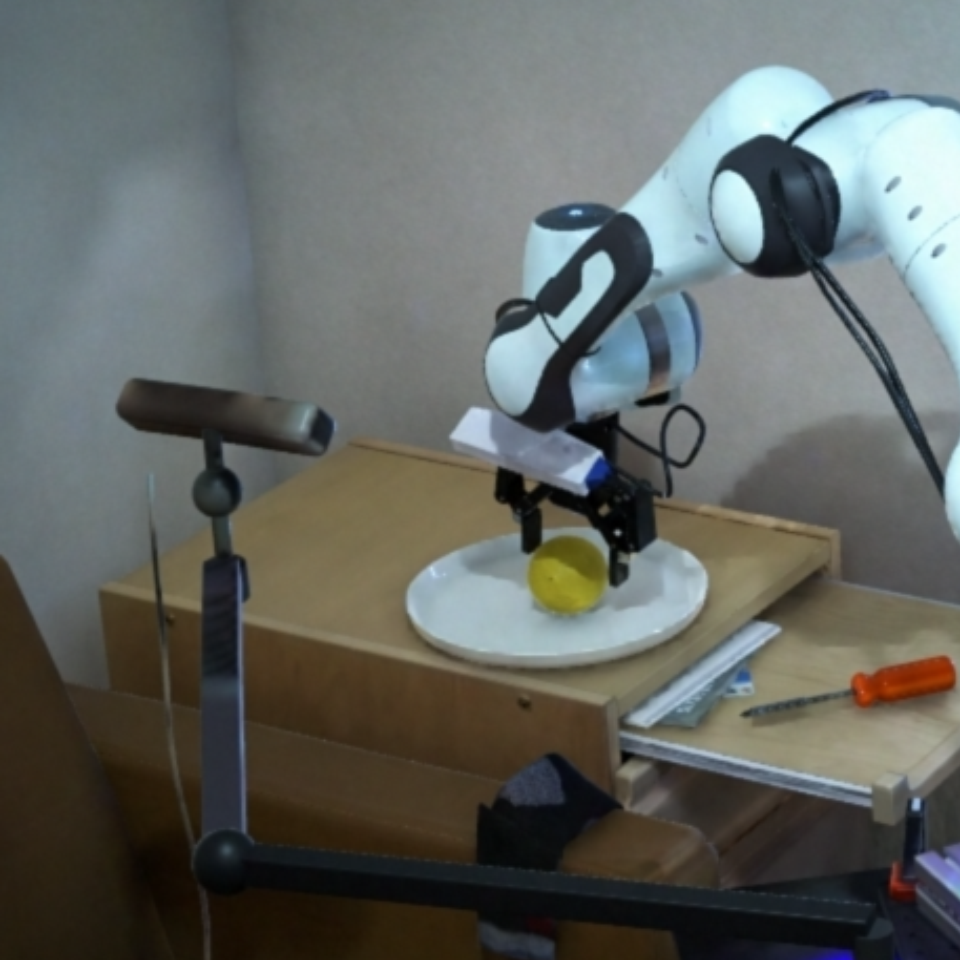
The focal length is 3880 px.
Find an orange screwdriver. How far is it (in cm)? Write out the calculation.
Position in the image: (898, 679)
Opposite edges: (739, 716), (955, 670)
Span in the image = sqrt((955 - 739)^2 + (716 - 670)^2) = 221 px
Physical span: about 19.0 cm
Depth = focal length * physical span / span in the image = 3880 * 19.0 / 221 = 333.6 cm
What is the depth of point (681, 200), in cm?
292.1
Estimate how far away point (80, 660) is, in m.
3.770
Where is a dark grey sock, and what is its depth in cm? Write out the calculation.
Position in the image: (559, 790)
Opposite edges: (502, 787), (563, 848)
Span in the image = sqrt((563 - 502)^2 + (848 - 787)^2) = 86 px
Physical span: about 6.9 cm
Depth = focal length * physical span / span in the image = 3880 * 6.9 / 86 = 311.3 cm
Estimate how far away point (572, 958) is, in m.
3.074
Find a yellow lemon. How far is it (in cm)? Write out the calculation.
Position in the image: (578, 580)
Opposite edges: (539, 602), (596, 546)
Span in the image = sqrt((596 - 539)^2 + (602 - 546)^2) = 80 px
Physical span: about 6.9 cm
Depth = focal length * physical span / span in the image = 3880 * 6.9 / 80 = 334.6 cm
